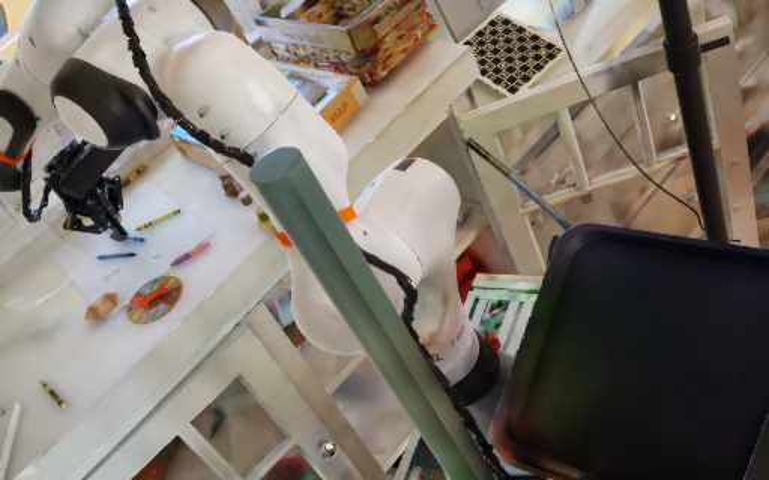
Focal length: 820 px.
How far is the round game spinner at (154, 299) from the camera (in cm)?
123.0
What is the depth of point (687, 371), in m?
0.859
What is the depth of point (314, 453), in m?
1.505
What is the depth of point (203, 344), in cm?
125.6
